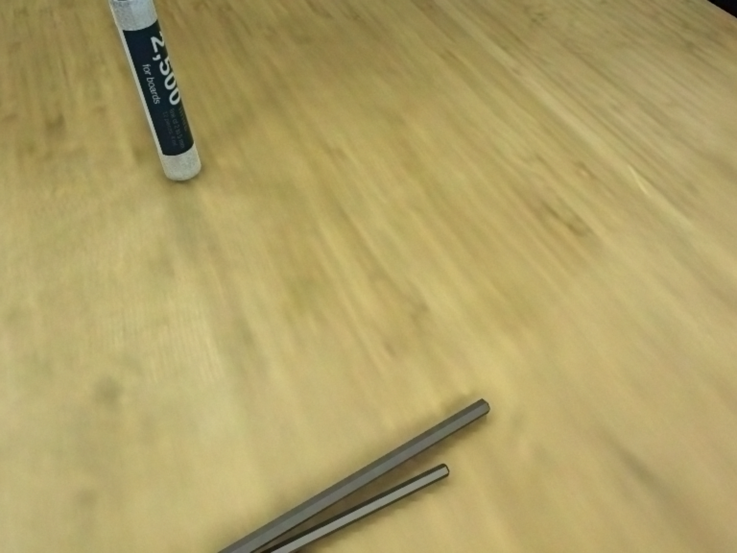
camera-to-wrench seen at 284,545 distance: 0.22 meters
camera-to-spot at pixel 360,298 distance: 0.29 meters
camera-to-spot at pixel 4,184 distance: 0.35 meters
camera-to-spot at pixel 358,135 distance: 0.37 meters
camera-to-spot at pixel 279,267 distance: 0.31 meters
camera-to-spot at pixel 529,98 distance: 0.38 meters
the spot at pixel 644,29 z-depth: 0.43 meters
